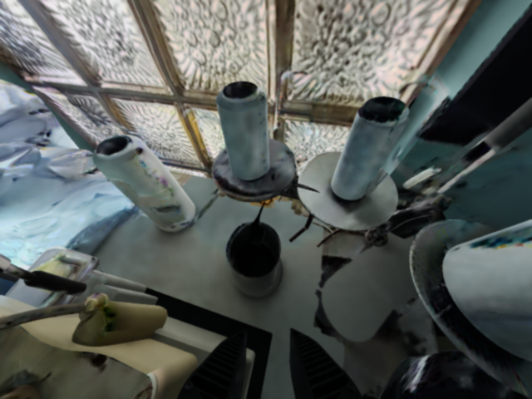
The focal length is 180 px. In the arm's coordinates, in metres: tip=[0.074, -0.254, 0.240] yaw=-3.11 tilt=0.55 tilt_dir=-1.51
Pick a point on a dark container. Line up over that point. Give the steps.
Dark container: pixel (263, 263)
Where the gripper would land: (269, 334)
Error right in the image ≈ -0.008 m
Error up in the image ≈ 0.095 m
Image right, in the arm's axes = (cos(yaw), sin(yaw)) = (cos(-3.11), sin(-3.11)) = (-1.000, -0.032)
Image up, in the arm's axes = (-sin(yaw), cos(yaw)) = (0.032, -1.000)
Move = error right · image right + error up · image up = -0.008 · (-1.000, -0.032) + 0.095 · (0.032, -1.000) = (0.011, -0.095) m
Target = tip + move = (0.074, -0.254) + (0.011, -0.095) = (0.085, -0.349) m
Length of the move = √(0.011² + (-0.095)²) = 0.096 m
Already lined up (within 0.02 m)? 0.096 ≥ 0.02, so no
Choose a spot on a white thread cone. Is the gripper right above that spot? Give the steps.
White thread cone: pixel (140, 163)
Where the gripper would land: (269, 334)
Error right in the image ≈ -0.154 m
Error up in the image ≈ 0.176 m
Image right, in the arm's axes = (cos(yaw), sin(yaw)) = (cos(-3.11), sin(-3.11)) = (-1.000, -0.032)
Image up, in the arm's axes = (-sin(yaw), cos(yaw)) = (0.032, -1.000)
Move = error right · image right + error up · image up = -0.154 · (-1.000, -0.032) + 0.176 · (0.032, -1.000) = (0.160, -0.171) m
Target = tip + move = (0.074, -0.254) + (0.160, -0.171) = (0.234, -0.425) m
Length of the move = √(0.160² + (-0.171)²) = 0.234 m
Lined up (within 0.02 m)? 0.234 ≥ 0.02, so no
